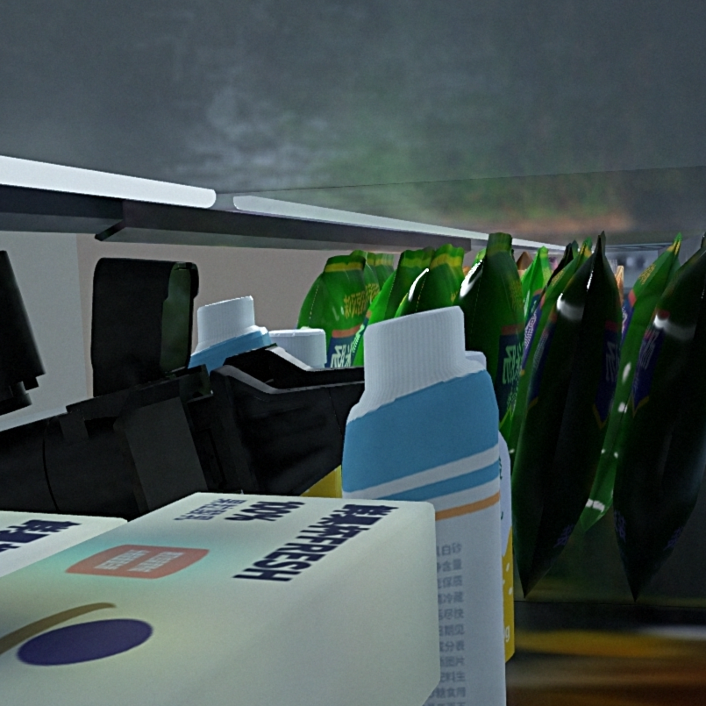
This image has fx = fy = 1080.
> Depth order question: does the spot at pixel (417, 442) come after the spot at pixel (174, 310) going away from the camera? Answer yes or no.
no
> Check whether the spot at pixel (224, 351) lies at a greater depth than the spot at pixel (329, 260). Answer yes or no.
no
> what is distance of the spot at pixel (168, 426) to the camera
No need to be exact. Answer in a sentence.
Seen from the camera, the spot at pixel (168, 426) lies at a depth of 36 cm.
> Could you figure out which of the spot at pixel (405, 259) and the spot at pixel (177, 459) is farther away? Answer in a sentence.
Measured from the camera, the farther of the spot at pixel (405, 259) and the spot at pixel (177, 459) is the spot at pixel (405, 259).
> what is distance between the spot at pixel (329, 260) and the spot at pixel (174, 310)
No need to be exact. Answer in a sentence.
Measured point to point, the spot at pixel (329, 260) and the spot at pixel (174, 310) are 27 cm apart.
